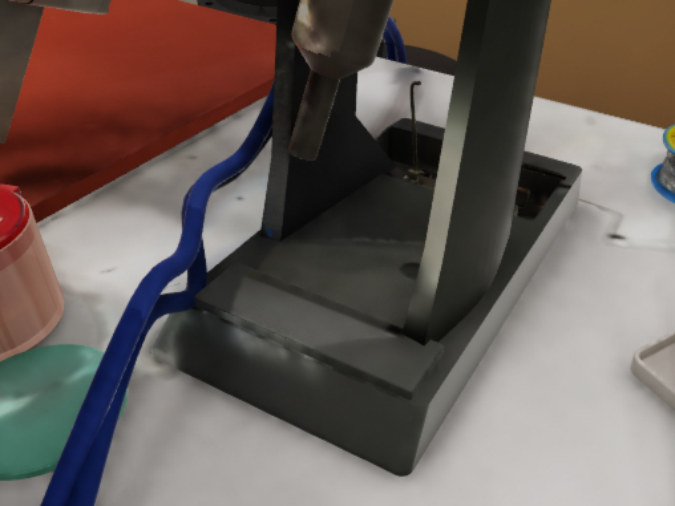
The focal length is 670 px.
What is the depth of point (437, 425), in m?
0.169
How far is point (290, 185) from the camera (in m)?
0.195
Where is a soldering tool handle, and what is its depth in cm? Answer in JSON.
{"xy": [331, 57], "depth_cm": 15.6}
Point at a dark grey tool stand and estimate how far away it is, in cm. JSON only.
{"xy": [310, 292], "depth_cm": 17.8}
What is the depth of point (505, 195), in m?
0.177
